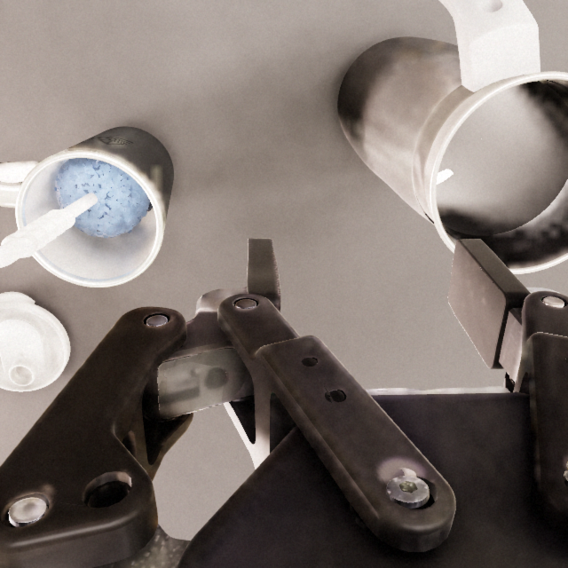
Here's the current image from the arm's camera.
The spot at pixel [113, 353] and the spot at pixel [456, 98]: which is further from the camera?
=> The spot at pixel [456, 98]
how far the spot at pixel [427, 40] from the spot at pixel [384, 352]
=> About 11.2 inches
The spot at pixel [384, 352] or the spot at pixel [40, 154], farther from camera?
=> The spot at pixel [384, 352]
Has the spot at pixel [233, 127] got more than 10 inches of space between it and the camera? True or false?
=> True
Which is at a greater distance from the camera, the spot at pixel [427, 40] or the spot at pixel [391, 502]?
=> The spot at pixel [427, 40]
